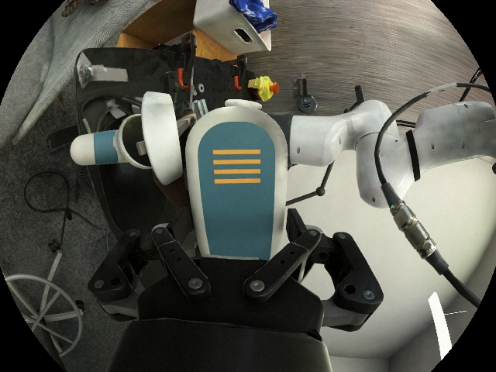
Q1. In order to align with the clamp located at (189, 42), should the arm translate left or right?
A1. left

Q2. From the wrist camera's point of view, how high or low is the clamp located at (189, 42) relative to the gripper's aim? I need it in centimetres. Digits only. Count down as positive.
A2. -24.0

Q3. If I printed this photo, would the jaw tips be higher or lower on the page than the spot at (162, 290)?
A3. higher

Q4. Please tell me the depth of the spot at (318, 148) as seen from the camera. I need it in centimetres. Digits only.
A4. 31.8

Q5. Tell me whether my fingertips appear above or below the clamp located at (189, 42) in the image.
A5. below

